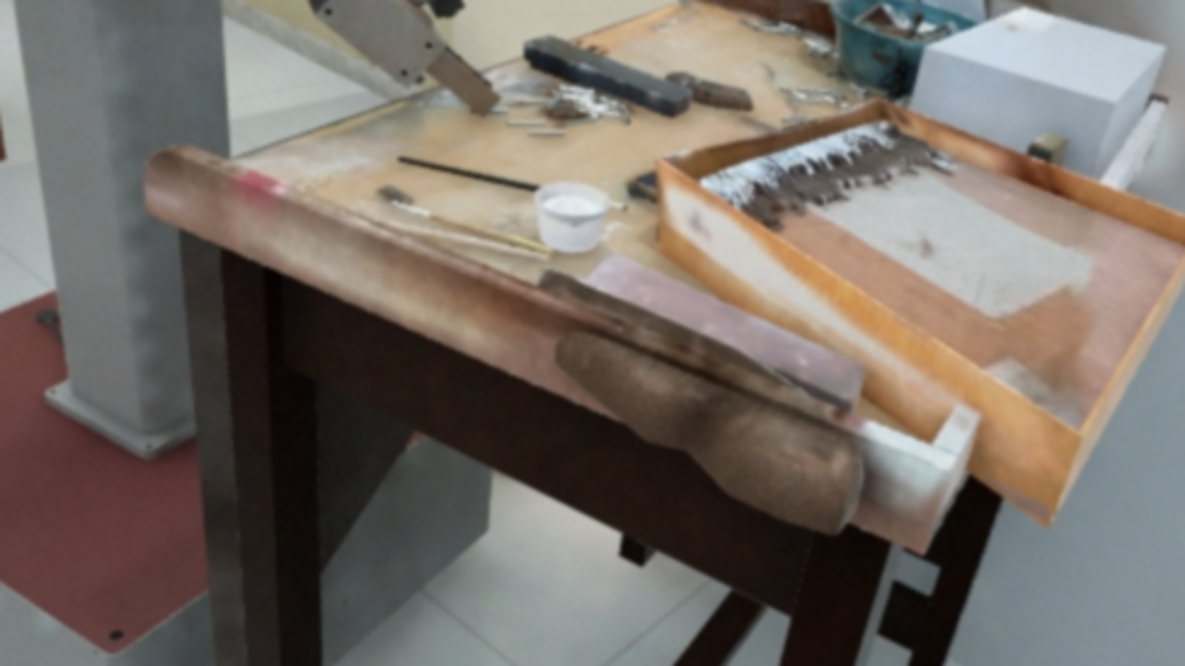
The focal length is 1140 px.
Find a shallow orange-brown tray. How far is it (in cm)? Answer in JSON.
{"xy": [948, 279], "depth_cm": 72.6}
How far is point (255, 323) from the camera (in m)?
0.78
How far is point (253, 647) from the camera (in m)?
0.94
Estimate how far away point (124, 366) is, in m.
1.24
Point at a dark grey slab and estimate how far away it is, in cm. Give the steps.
Pixel: (650, 90)
Edge pixels: (523, 42), (690, 107)
Apparent size = √((690 − 523)² + (107 − 42)²) = 179 px
Physical size ≈ 17.1 cm
Depth = focal length × physical size ÷ apparent size = 1140 × 17.1 ÷ 179 = 108.9 cm
